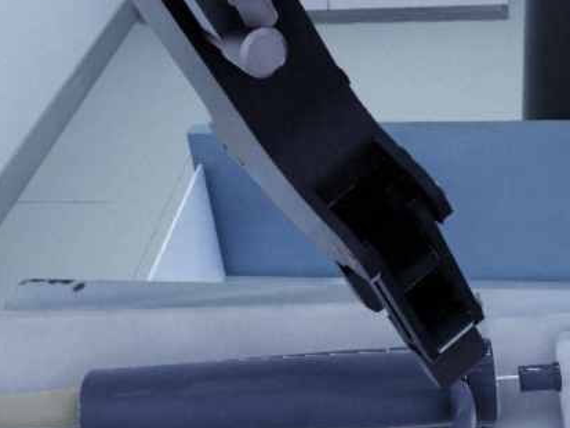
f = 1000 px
Input: distance from camera to pixel (156, 274)?
Output: It's 49.9 cm away.
Input: How much larger is the depth of pixel (140, 147) than that of pixel (166, 31)?
Output: Pixel (140, 147) is farther by 182.5 cm.
Input: Judging by depth only, is pixel (293, 394) nearer to the viewer than pixel (159, 188)? Yes or no?
Output: Yes.
Input: Is the gap between the camera and pixel (71, 383) smaller than 17 cm? Yes or no?
Output: No.
Input: Depth of pixel (518, 47) from the viewer?
Output: Pixel (518, 47) sits about 220.3 cm away.
